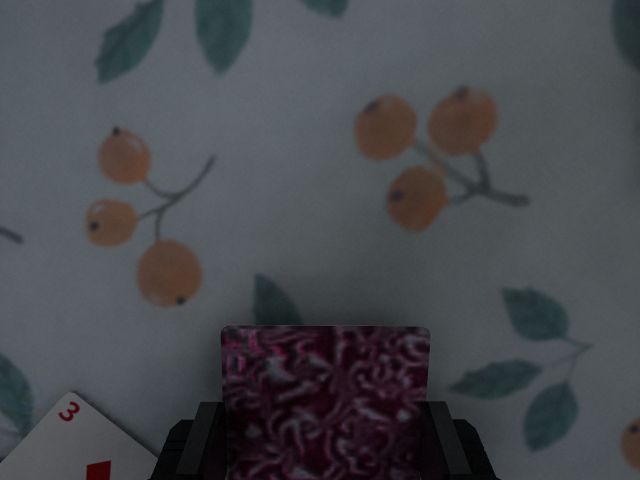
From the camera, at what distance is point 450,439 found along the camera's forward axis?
0.169 meters

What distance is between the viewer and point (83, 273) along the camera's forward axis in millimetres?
218

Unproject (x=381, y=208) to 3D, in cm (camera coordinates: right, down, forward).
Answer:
(1.9, -1.0, 21.1)

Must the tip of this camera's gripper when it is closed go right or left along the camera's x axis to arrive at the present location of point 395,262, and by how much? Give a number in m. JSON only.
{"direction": "right", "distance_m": 0.023}

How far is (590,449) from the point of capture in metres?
0.232

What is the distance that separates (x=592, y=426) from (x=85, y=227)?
182mm

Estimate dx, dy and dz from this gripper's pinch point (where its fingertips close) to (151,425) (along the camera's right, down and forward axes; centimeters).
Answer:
(-5.9, 0.9, 4.2)

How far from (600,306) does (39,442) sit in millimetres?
195

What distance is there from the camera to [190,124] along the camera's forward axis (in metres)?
0.206

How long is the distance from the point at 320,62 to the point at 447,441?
0.371 ft

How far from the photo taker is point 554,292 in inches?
8.56

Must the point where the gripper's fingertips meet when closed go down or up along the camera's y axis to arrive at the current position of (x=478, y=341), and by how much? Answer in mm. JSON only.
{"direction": "up", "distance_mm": 22}

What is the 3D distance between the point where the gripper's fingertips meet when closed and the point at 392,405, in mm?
22

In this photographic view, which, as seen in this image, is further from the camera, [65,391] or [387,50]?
[65,391]

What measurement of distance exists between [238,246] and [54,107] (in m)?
0.070

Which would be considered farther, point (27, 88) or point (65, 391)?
point (65, 391)

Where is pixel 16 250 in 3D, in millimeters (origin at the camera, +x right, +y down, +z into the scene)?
(-98, 3, 217)

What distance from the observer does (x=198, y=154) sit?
0.208 metres

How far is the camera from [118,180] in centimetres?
21.0

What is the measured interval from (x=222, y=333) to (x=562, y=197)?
113 millimetres

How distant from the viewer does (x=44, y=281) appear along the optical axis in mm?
219

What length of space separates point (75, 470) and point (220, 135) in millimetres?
129

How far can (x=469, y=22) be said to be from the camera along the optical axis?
0.197 m

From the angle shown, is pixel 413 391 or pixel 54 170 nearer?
pixel 413 391

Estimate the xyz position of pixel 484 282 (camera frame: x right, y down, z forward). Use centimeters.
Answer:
(5.3, 1.4, 21.7)
